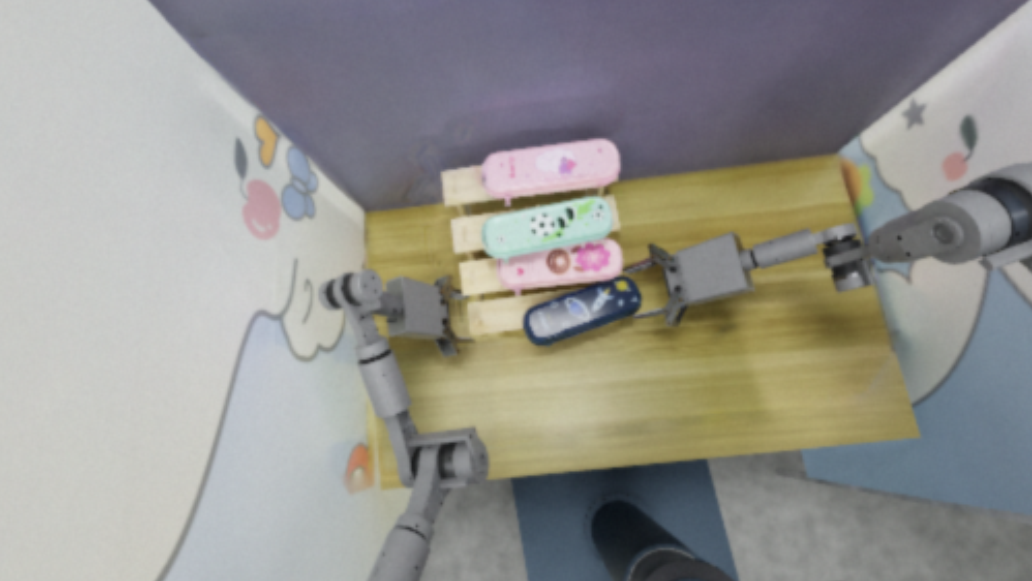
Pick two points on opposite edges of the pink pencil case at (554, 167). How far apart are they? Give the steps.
Actual size: about 21.8 cm
Edges: (482, 183), (618, 154)
Size in the image = sqrt((618 - 482)^2 + (183 - 154)^2) = 139 px
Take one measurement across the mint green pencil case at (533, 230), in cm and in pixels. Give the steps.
Actual size: about 21.7 cm
Edges: (484, 244), (611, 210)
Size in the image = sqrt((611 - 484)^2 + (244 - 210)^2) = 131 px
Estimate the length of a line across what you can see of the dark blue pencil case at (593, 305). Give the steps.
Actual size: about 21.8 cm
Edges: (525, 332), (638, 289)
Size in the image = sqrt((638 - 525)^2 + (332 - 289)^2) = 121 px
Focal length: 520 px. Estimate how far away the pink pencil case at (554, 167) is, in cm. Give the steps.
Depth = focal length * actual size / size in the image = 520 * 21.8 / 139 = 81.6 cm
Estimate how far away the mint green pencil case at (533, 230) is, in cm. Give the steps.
Depth = focal length * actual size / size in the image = 520 * 21.7 / 131 = 86.1 cm
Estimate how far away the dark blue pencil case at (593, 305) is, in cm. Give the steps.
Depth = focal length * actual size / size in the image = 520 * 21.8 / 121 = 93.7 cm
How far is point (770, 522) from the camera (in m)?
1.552
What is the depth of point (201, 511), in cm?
61.3
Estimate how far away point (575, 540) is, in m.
1.394
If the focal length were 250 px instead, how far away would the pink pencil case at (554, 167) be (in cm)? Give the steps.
Depth = focal length * actual size / size in the image = 250 * 21.8 / 139 = 39.2 cm
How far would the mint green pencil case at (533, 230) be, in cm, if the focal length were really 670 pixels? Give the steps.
Depth = focal length * actual size / size in the image = 670 * 21.7 / 131 = 111.0 cm
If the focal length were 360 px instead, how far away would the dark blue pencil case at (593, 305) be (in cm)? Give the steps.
Depth = focal length * actual size / size in the image = 360 * 21.8 / 121 = 64.9 cm
